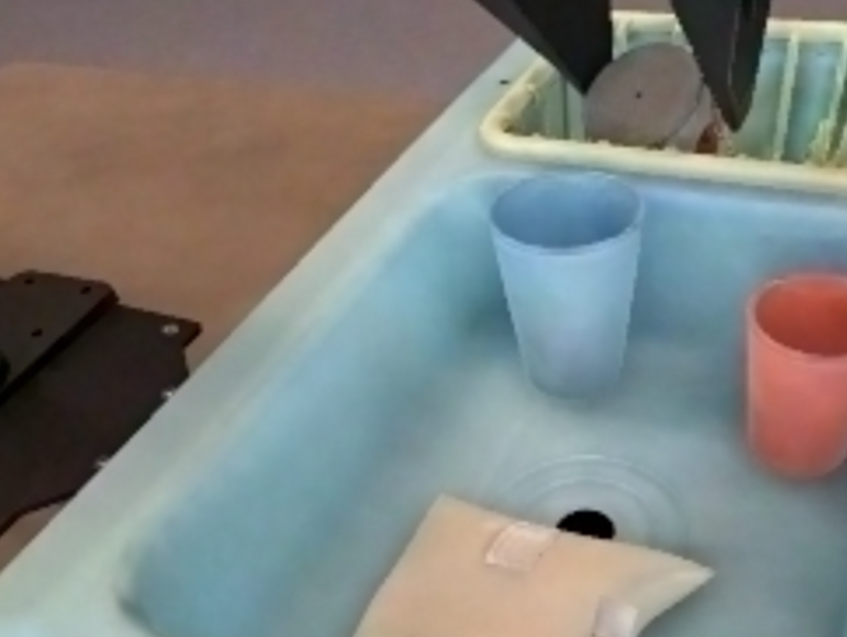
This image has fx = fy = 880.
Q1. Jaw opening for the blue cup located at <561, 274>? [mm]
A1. roughly 41 mm

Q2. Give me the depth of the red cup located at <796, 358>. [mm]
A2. roughly 241 mm

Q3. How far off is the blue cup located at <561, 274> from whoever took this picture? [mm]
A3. roughly 269 mm

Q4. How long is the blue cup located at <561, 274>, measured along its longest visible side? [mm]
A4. roughly 77 mm

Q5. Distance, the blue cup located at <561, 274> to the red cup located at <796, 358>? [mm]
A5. roughly 74 mm

